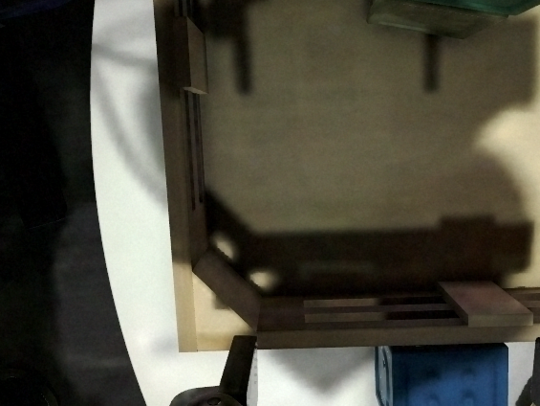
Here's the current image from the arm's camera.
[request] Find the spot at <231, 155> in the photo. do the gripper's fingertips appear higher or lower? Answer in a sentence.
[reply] The gripper's fingertips are lower in the photo.
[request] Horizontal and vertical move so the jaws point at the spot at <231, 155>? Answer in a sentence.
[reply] Before approaching the spot at <231, 155>, the arm must first move 65 mm to the left and 57 mm up.
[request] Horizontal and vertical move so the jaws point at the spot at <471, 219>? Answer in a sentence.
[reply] Before approaching the spot at <471, 219>, the arm must first move 66 mm to the right and 22 mm up.
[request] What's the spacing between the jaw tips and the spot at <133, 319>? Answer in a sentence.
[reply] The distance separating the spot at <133, 319> from the fingertips is 173 mm.
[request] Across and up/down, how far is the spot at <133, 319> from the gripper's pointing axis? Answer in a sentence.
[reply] The in-plane displacement from the gripper axis to the spot at <133, 319> amounts to 125 mm to the left and 38 mm down.
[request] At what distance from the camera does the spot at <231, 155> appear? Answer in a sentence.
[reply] The spot at <231, 155> lies at roughly 264 mm from the camera.
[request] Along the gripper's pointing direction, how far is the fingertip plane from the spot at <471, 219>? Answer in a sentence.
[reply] The forward offset of the spot at <471, 219> from the gripper's fingertips along the gripper's axis is 111 mm.
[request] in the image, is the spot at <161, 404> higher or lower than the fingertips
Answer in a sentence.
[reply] The spot at <161, 404> is lower in the image.
